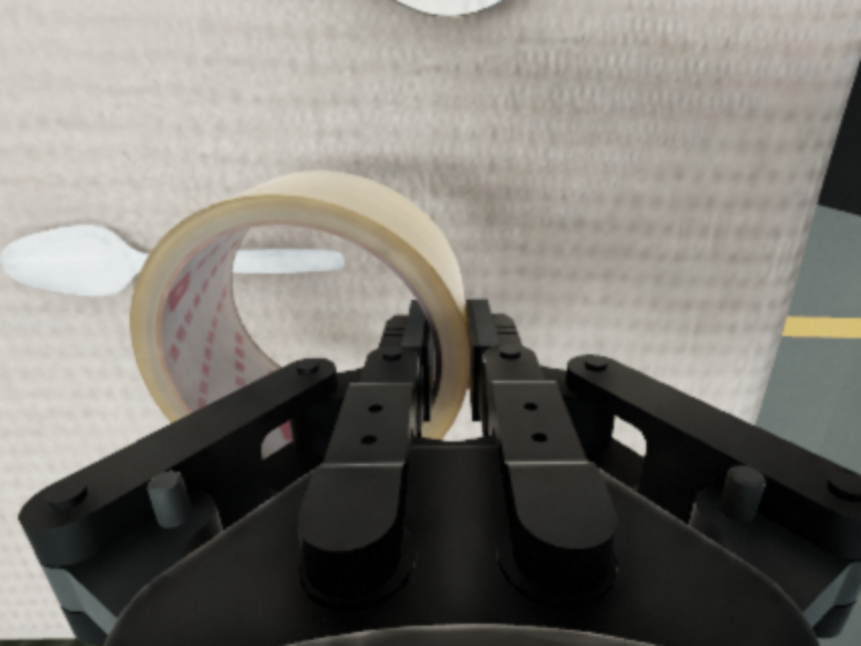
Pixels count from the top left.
What's the distance from the claw tips to the white plastic spoon seen at [65, 250] (mm)? Format: JSON
=> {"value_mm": 182}
